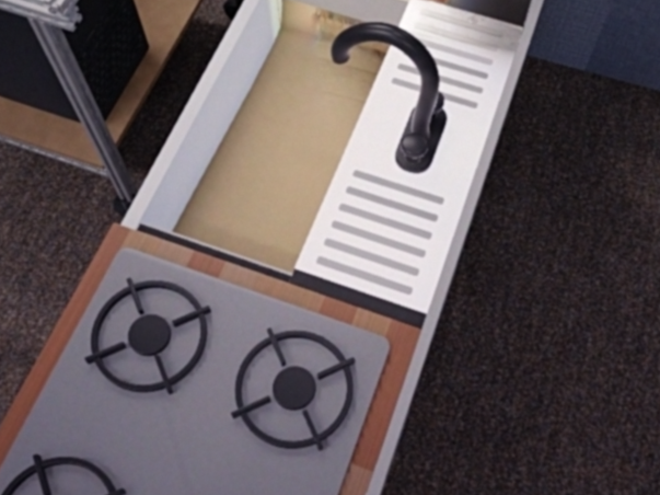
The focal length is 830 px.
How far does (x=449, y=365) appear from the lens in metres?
1.21

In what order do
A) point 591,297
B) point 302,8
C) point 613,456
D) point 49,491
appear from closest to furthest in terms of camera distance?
point 49,491, point 302,8, point 613,456, point 591,297

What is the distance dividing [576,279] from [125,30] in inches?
29.83

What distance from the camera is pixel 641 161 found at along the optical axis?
4.419 ft

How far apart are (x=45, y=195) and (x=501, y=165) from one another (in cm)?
73.8

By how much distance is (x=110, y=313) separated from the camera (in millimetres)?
687

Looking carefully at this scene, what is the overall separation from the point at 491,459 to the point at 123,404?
0.65 meters

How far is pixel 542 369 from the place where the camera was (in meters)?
1.21

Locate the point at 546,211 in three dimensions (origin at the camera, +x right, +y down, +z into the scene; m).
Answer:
(0.346, -0.057, 1.312)

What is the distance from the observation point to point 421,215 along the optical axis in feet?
2.38

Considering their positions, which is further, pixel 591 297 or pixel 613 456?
pixel 591 297

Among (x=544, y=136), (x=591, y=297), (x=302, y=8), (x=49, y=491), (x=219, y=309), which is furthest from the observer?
(x=544, y=136)

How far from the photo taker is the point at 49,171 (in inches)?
53.39

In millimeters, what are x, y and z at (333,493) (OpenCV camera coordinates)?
(3, 181, 626)

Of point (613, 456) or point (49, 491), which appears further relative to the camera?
point (613, 456)

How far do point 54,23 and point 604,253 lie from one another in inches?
34.00

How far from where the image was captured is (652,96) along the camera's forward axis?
4.590 ft

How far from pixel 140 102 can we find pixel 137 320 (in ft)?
1.99

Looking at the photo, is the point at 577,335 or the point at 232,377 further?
the point at 577,335

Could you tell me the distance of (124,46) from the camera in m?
1.16

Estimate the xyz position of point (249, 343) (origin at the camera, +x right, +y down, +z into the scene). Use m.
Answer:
(-0.065, 0.076, 0.675)

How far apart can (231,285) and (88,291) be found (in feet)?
0.39

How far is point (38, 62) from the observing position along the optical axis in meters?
1.07
